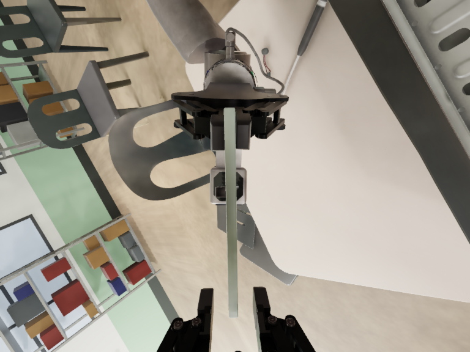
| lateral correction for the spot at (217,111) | Left by 0.009 metres |
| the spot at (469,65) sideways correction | Right by 0.168 metres |
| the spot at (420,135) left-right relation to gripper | Right |
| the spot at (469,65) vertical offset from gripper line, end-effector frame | Up by 0.151 metres |
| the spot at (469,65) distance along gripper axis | 0.048 metres |
